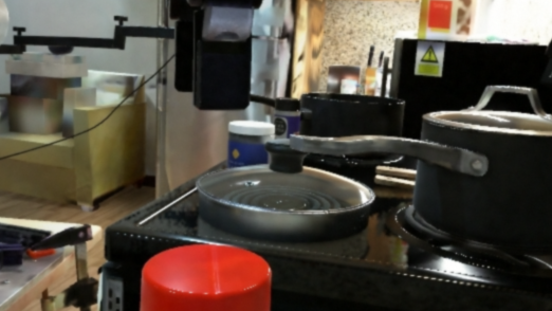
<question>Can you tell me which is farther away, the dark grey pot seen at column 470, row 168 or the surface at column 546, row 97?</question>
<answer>The surface at column 546, row 97</answer>
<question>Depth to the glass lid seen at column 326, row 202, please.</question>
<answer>53.1 cm</answer>
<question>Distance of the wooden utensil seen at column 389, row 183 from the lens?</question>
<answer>75.3 cm</answer>
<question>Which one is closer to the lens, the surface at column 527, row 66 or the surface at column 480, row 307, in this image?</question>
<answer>The surface at column 480, row 307</answer>
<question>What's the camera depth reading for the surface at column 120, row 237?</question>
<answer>50.4 cm</answer>
